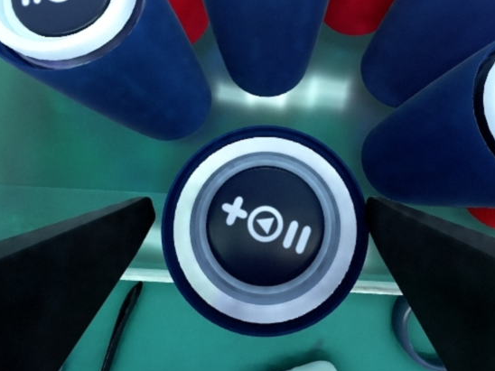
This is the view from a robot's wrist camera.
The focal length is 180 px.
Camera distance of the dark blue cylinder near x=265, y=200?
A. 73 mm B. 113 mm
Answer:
A
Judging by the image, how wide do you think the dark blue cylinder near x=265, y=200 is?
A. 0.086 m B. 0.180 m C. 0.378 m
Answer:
A
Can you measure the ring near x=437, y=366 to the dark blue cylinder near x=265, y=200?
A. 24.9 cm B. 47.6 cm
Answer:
A
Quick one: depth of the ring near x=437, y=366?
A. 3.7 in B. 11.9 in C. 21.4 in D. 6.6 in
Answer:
D
